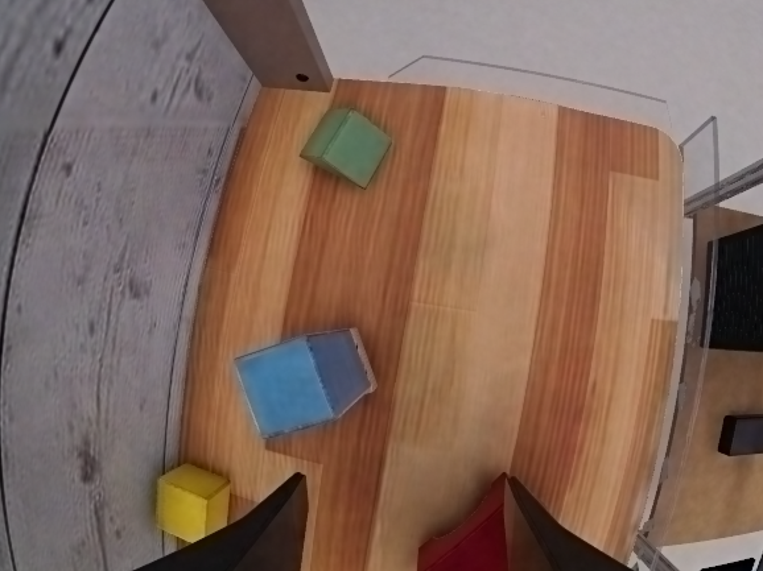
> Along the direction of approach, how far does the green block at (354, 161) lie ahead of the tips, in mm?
93 millimeters
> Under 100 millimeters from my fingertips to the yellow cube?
No
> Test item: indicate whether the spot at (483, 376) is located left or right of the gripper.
Right
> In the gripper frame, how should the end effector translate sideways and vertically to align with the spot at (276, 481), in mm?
Left: 69 millimeters / down: 46 millimeters
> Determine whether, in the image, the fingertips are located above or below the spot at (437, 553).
Above
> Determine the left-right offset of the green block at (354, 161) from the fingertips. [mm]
Left: 29 millimeters
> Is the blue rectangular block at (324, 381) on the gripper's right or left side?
Left
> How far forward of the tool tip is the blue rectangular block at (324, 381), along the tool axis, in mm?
21 millimeters
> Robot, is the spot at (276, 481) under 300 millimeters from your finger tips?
Yes
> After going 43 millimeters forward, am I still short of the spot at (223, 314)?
Yes
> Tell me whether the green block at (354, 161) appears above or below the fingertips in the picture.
Above
